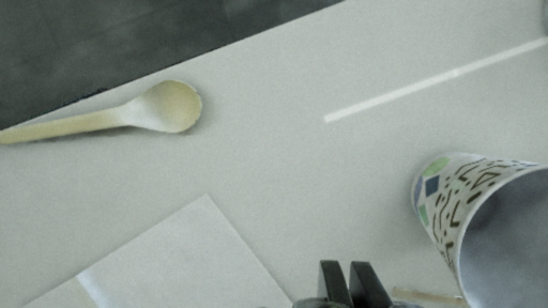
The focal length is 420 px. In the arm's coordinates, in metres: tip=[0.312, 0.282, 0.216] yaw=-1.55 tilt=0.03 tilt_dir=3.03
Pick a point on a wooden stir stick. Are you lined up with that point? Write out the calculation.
Wooden stir stick: at (424, 294)
Spot straight below the gripper: (312, 188)
Error right in the image ~ 0.089 m
Error up in the image ~ -0.078 m
Image right, in the arm's axes = (cos(yaw), sin(yaw)) = (cos(-1.55), sin(-1.55)) = (0.021, -1.000)
Image up, in the arm's axes = (-sin(yaw), cos(yaw)) = (1.000, 0.021)
Move = error right * image right + error up * image up = 0.089 * (0.021, -1.000) + (-0.078) * (1.000, 0.021) = (-0.076, -0.091) m
New position = tip + move = (0.312, 0.282) + (-0.076, -0.091) = (0.236, 0.191) m
Length of the move = sqrt((-0.076)**2 + (-0.091)**2) = 0.119 m
Lined up (within 0.02 m)? 0.119 >= 0.02, so no
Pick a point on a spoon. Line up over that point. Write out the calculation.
Spoon: at (169, 109)
Spot straight below the gripper: (312, 188)
Error right in the image ~ -0.102 m
Error up in the image ~ 0.052 m
Image right, in the arm's axes = (cos(yaw), sin(yaw)) = (cos(-1.55), sin(-1.55)) = (0.021, -1.000)
Image up, in the arm's axes = (-sin(yaw), cos(yaw)) = (1.000, 0.021)
Move = error right * image right + error up * image up = -0.102 * (0.021, -1.000) + 0.052 * (1.000, 0.021) = (0.050, 0.103) m
New position = tip + move = (0.312, 0.282) + (0.050, 0.103) = (0.362, 0.385) m
Length of the move = sqrt(0.050**2 + 0.103**2) = 0.114 m
Lined up already (within 0.02 m)? 0.114 >= 0.02, so no
